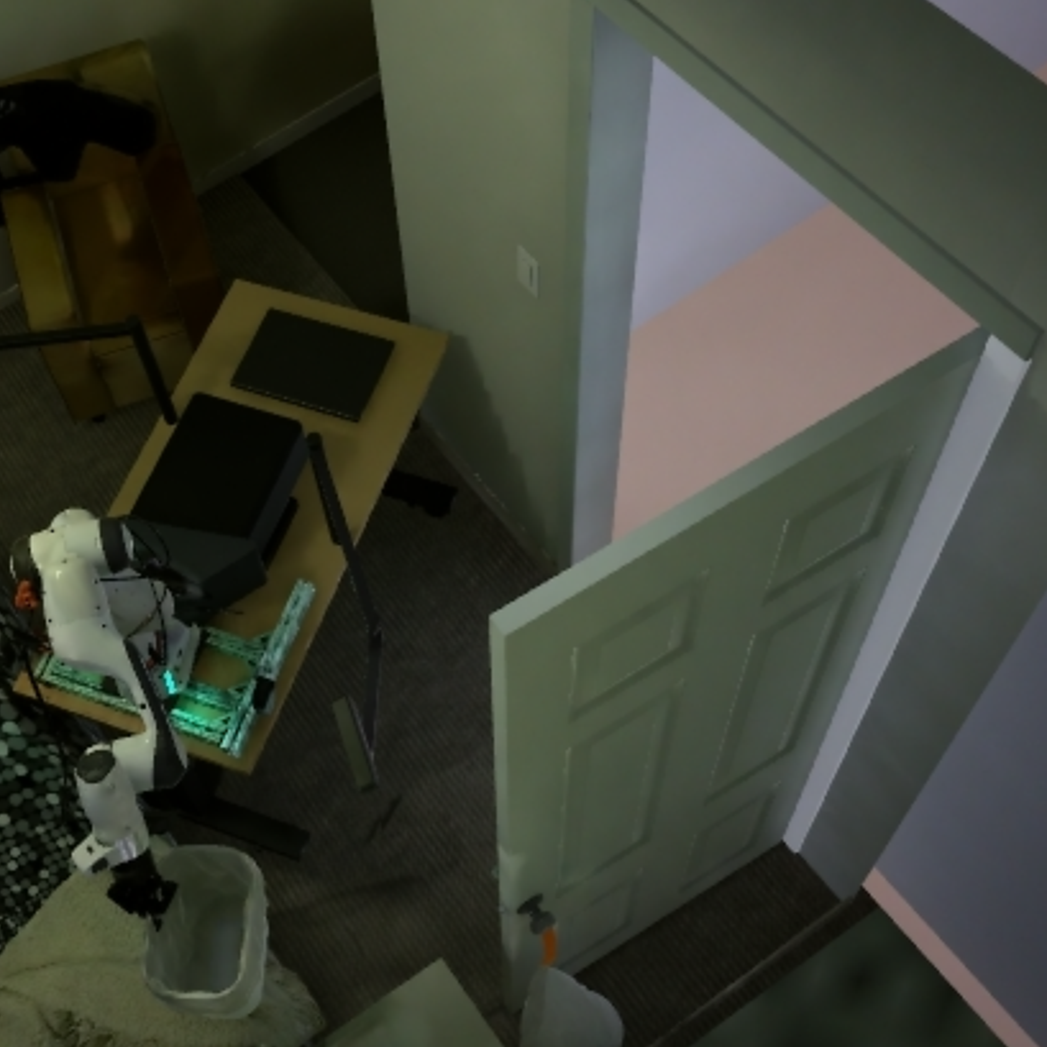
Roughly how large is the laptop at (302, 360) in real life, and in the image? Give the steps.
True size ≈ 34.2 cm
Edges: (249, 345), (378, 383)
Apparent size = √((378 - 249)² + (383 - 345)²) = 134 px
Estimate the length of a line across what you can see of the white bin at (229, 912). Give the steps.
True size ≈ 28.2 cm
Edges: (197, 1013), (214, 844)
Apparent size = √((214 - 197)² + (1013 - 844)²) = 170 px
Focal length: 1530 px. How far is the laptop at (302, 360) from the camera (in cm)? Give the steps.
Depth = focal length · true size / apparent size = 1530 · 34.2 / 134 = 390.5 cm
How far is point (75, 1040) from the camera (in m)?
2.901
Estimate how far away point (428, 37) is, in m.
2.997
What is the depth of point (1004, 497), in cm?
219.8
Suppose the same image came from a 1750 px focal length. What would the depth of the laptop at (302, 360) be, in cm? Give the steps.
Depth = focal length · true size / apparent size = 1750 · 34.2 / 134 = 446.6 cm
